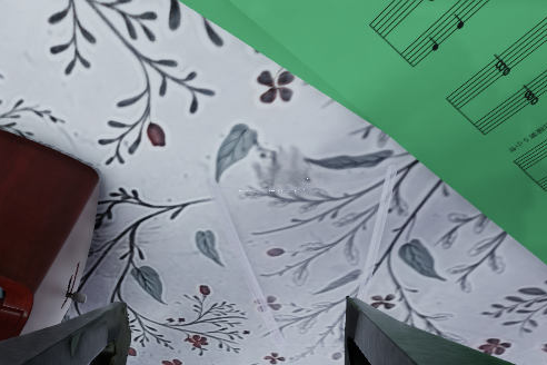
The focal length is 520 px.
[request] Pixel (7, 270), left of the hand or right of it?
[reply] Left.
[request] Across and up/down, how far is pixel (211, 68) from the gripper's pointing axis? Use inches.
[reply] 0.4 in left, 2.7 in up.
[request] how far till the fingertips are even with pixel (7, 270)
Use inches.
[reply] Around 1.1 in.
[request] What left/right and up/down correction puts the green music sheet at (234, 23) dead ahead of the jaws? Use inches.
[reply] 0.0 in left, 3.4 in up.
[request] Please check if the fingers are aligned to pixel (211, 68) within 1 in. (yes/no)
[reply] No.
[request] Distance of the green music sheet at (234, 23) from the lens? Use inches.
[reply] Around 7.1 in.
